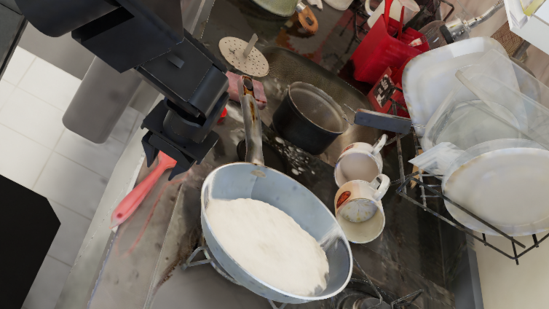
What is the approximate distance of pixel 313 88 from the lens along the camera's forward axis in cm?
181.5

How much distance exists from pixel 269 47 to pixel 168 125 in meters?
0.71

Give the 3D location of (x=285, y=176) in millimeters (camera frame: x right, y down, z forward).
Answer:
(16, 34, 1344)

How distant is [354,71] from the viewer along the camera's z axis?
2015 millimetres

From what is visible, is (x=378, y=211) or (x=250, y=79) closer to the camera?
(x=250, y=79)

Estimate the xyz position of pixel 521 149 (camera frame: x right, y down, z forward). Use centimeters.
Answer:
(36.1, -0.7, 127.0)

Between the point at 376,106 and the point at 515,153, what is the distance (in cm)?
68.3

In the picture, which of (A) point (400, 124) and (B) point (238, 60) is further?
(B) point (238, 60)

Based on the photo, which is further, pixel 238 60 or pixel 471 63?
pixel 238 60

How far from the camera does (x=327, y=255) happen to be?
1.31 meters

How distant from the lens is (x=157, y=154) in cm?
132.6

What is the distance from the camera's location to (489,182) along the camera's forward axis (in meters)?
1.32

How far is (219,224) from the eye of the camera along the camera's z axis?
122.5cm

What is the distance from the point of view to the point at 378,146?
155.2cm

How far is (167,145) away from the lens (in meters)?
1.25

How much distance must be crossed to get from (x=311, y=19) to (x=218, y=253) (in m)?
1.04

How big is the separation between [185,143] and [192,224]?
13.1 centimetres
